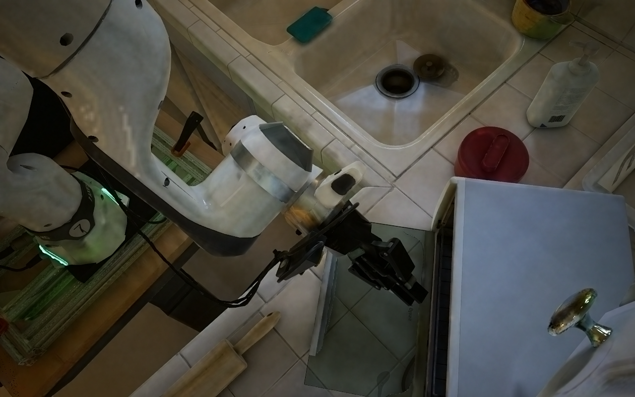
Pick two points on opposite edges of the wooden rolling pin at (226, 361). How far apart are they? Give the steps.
Real size ≈ 5.7 cm
Edge pixels: (213, 347), (238, 375)
Size in the image = sqrt((238 - 213)^2 + (375 - 347)^2) = 38 px
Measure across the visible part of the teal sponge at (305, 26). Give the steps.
Real size ≈ 9.8 cm
Edge pixels: (294, 36), (325, 11)
Size in the image = sqrt((325 - 294)^2 + (36 - 11)^2) = 40 px
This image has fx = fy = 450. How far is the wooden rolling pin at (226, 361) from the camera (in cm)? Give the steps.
Distance = focal length * real size / size in the image = 450 * 5.7 / 38 = 67.5 cm
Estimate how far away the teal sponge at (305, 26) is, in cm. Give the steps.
Distance = focal length * real size / size in the image = 450 * 9.8 / 40 = 110.2 cm
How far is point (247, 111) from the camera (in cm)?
116.7
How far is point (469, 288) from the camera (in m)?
0.54
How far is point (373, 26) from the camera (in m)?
1.17
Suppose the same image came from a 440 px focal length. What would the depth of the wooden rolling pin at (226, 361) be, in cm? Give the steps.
Distance = focal length * real size / size in the image = 440 * 5.7 / 38 = 66.0 cm
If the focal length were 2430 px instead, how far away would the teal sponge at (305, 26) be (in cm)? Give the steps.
Distance = focal length * real size / size in the image = 2430 * 9.8 / 40 = 595.4 cm
